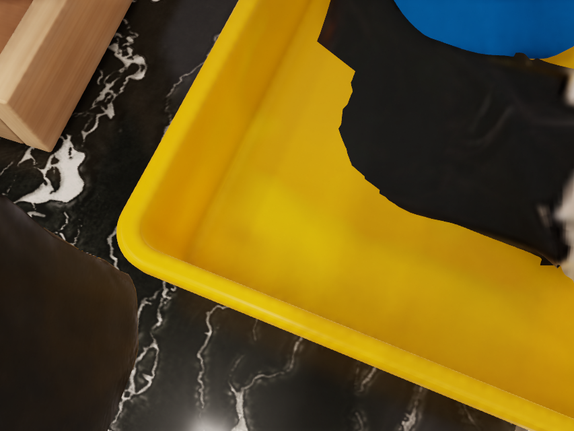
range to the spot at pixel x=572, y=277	278 millimetres
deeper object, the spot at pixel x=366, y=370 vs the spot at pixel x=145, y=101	The spot at pixel x=145, y=101
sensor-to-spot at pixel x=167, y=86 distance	328 millimetres
